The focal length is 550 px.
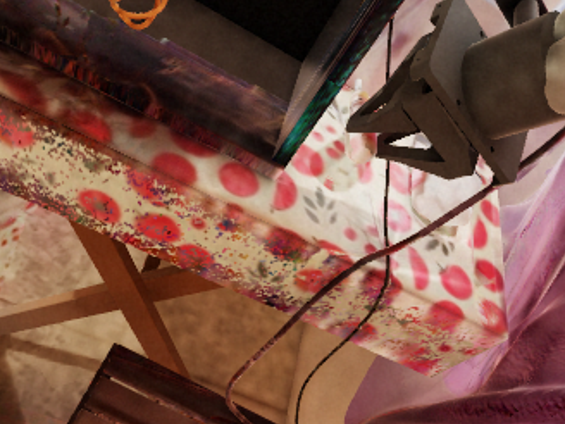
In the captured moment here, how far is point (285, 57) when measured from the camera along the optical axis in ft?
1.75

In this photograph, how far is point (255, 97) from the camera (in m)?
0.48

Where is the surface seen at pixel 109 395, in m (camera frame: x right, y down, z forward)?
(-0.202, 0.216, 0.619)

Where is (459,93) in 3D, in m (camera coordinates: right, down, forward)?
(0.099, -0.064, 0.314)

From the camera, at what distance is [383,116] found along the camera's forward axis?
0.34 meters

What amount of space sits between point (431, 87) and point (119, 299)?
22.20 inches

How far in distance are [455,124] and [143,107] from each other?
22.8 cm

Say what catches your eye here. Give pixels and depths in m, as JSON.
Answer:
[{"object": "black power cord", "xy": [383, 252], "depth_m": 0.427}]

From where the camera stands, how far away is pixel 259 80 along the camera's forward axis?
49.3 centimetres

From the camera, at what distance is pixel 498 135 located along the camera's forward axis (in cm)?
32.5

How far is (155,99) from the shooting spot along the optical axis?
16.55 inches

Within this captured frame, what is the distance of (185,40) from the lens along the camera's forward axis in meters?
0.48

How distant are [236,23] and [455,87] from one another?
0.27 meters

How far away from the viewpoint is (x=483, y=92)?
307 millimetres
